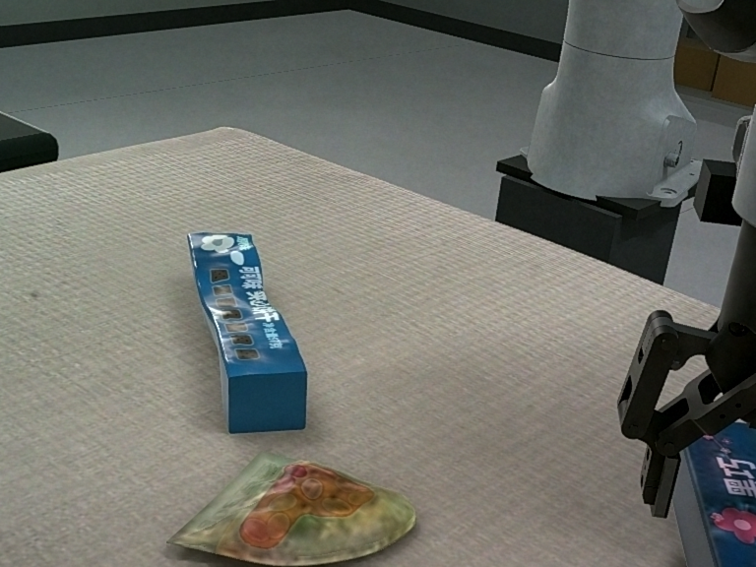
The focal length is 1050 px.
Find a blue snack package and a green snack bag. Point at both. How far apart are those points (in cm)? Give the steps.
Blue snack package: at (256, 398), depth ~ 59.9 cm
Green snack bag: at (297, 505), depth ~ 51.7 cm
Difference across the image ~ 5.3 cm
Depth difference = 59.9 - 51.7 = 8.2 cm
Total distance = sqrt(difference across the image**2 + depth difference**2) = sqrt(5.3**2 + 8.2**2) = 9.8 cm
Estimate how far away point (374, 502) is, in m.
0.532
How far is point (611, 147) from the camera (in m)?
1.028
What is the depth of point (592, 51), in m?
1.011
